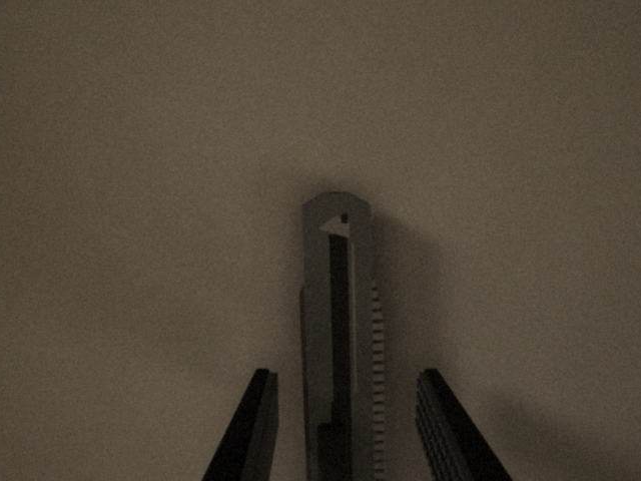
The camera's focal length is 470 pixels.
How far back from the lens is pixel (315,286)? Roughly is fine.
about 15 centimetres
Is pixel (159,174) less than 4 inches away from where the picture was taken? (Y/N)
N
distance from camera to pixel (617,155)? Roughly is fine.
about 16 centimetres
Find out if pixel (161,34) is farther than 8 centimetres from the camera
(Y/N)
Y
